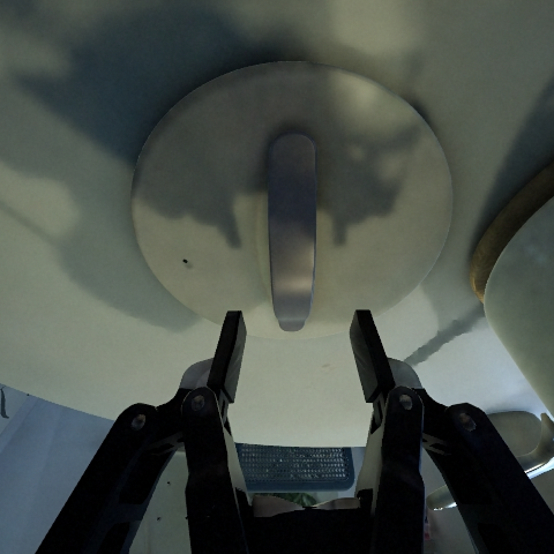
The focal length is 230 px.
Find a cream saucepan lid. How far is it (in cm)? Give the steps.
Pixel: (320, 210)
Opposite edges: (130, 200), (452, 200)
Size in the image = 452 − 130 = 322 px
Actual size ≈ 17.8 cm
Distance from the camera = focal length × actual size ÷ size in the image = 230 × 17.8 ÷ 322 = 12.7 cm
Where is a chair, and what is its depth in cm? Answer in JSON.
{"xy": [270, 485], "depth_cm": 81.1}
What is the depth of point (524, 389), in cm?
37.1
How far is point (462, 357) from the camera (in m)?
0.292
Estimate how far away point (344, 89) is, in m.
0.094
